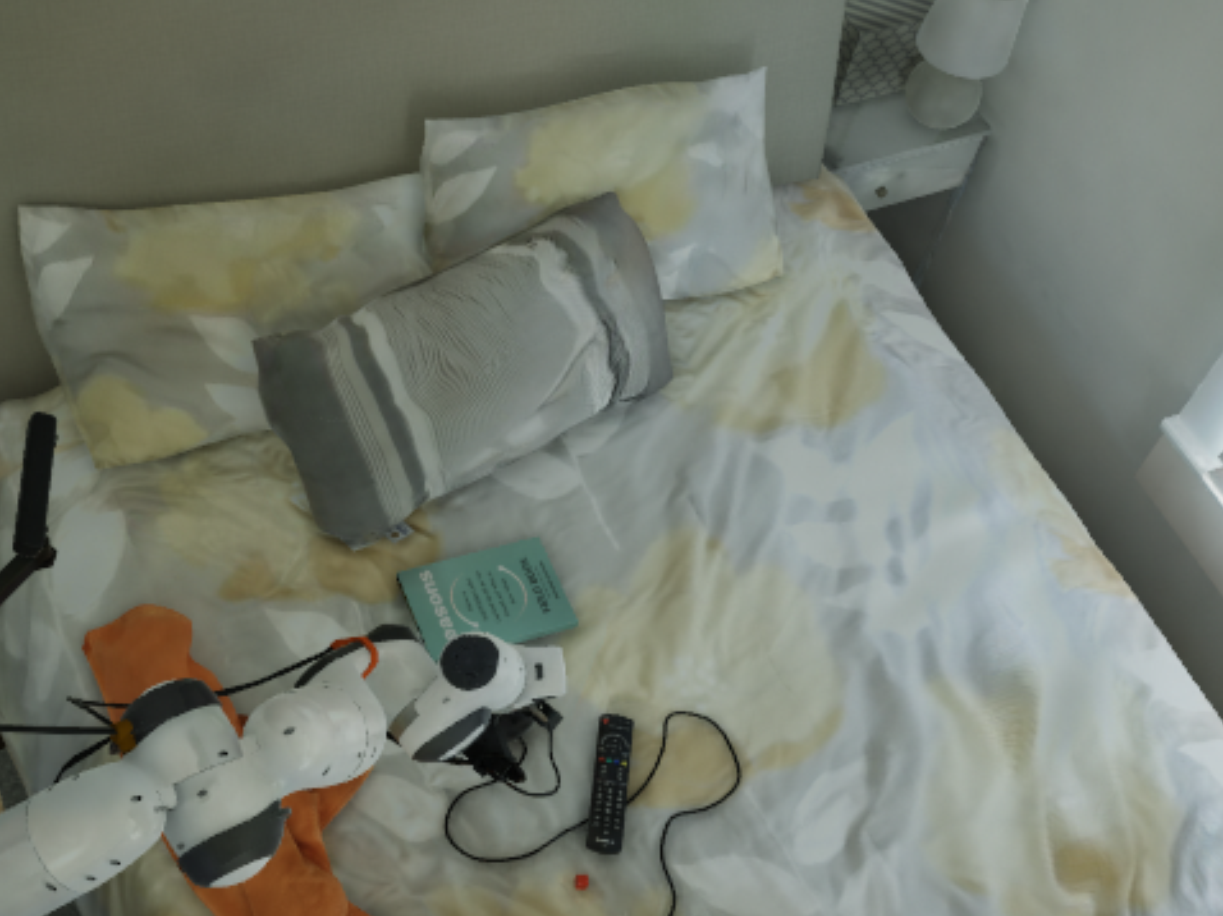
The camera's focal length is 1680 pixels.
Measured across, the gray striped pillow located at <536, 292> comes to 0.31 m.
